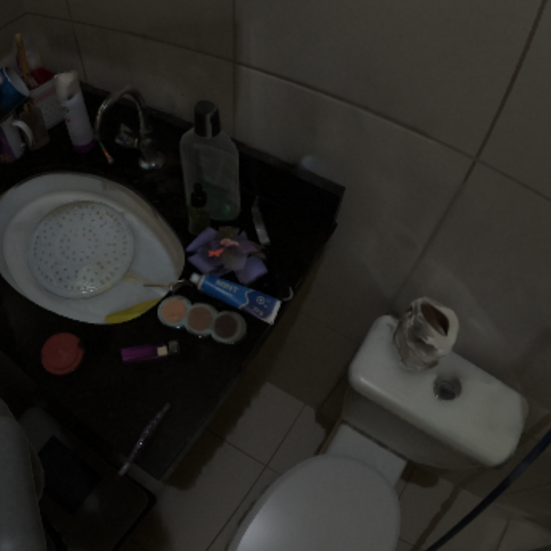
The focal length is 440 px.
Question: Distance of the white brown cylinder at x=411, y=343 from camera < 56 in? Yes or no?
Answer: yes

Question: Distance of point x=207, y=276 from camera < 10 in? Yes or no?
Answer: no

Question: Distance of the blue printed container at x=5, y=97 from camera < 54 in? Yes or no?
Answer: yes

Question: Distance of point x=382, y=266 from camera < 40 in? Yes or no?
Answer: yes

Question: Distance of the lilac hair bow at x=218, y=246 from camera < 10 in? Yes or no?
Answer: no

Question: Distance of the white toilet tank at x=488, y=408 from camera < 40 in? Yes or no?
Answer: yes

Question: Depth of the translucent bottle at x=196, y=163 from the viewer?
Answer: ~23.4 in

